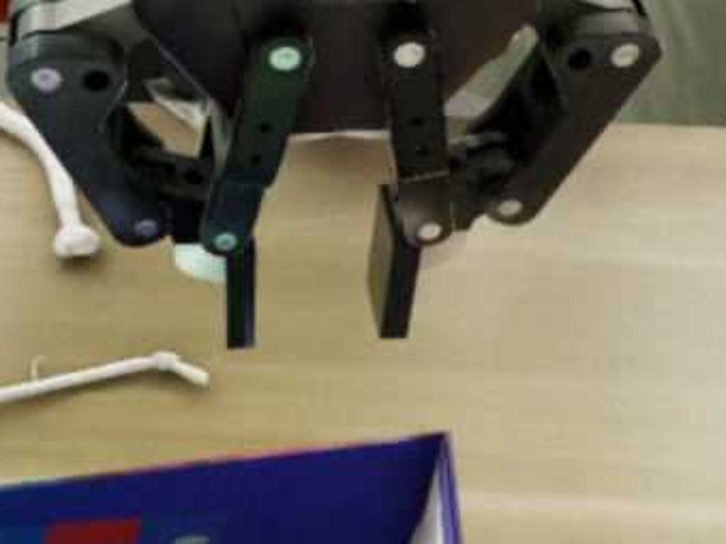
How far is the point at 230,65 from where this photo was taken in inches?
10.01

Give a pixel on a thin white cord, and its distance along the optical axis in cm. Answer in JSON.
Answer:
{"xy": [157, 360], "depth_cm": 67.2}

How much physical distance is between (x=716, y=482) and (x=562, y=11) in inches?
17.67

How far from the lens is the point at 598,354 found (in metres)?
0.710

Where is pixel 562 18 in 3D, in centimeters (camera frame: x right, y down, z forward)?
(4.2, -5.4, 26.6)

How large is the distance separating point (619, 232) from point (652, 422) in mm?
139

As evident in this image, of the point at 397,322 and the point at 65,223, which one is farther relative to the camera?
the point at 65,223

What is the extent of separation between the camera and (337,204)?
30.44 inches

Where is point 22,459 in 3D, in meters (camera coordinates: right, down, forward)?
(-0.173, 0.095, 0.638)

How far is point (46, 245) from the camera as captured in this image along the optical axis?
735mm

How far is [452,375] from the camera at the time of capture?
69.3cm

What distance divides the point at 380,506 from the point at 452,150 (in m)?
0.145

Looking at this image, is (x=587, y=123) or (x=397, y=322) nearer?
(x=587, y=123)

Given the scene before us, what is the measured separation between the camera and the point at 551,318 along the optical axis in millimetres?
725

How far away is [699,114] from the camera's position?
6.316 ft

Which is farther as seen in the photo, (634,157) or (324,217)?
(634,157)

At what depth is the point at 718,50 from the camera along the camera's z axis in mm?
2034

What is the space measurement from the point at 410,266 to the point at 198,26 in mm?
90
